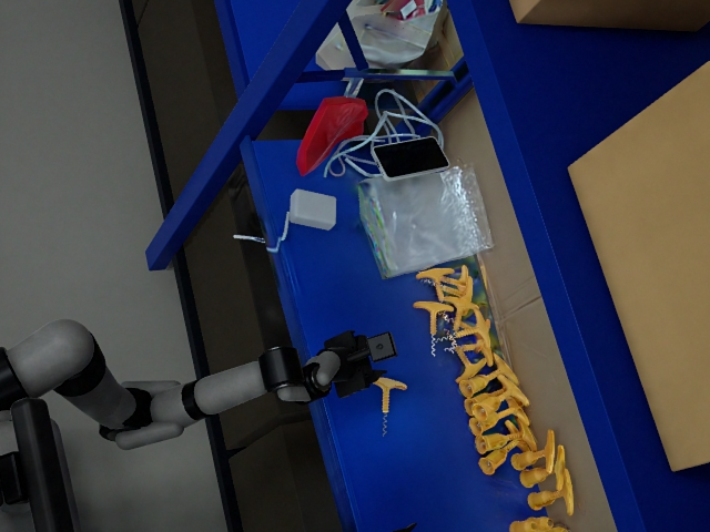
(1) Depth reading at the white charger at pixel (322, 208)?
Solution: about 180 centimeters
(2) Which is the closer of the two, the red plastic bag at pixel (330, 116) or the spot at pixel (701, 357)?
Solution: the spot at pixel (701, 357)
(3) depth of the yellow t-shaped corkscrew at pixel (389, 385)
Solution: about 175 centimeters
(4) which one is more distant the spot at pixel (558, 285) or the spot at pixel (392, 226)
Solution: the spot at pixel (392, 226)
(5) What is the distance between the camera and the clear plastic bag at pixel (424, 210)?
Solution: about 192 centimeters
